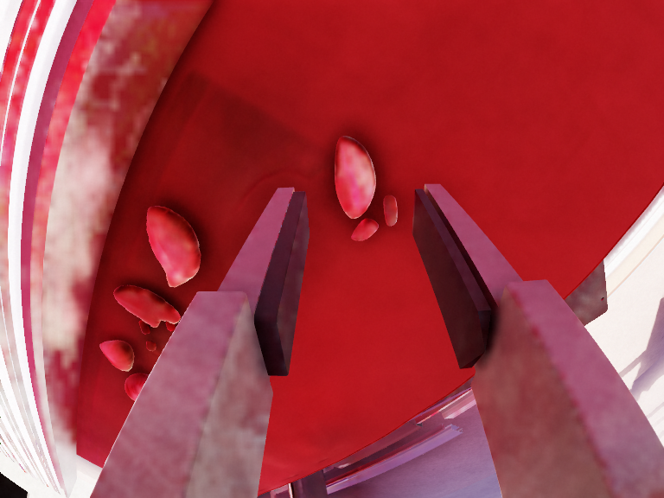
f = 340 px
the long ribbed slab at (104, 117) z distance from camera - 7.5 cm
Euclidean the long ribbed slab at (104, 117)–the garlic clove at (357, 190) - 8.1 cm
point (555, 112) → point (299, 453) length - 27.2 cm
deeper object, the garlic clove at (357, 190) vs point (299, 453) - Point (299, 453)
point (130, 341) camera depth - 17.0 cm
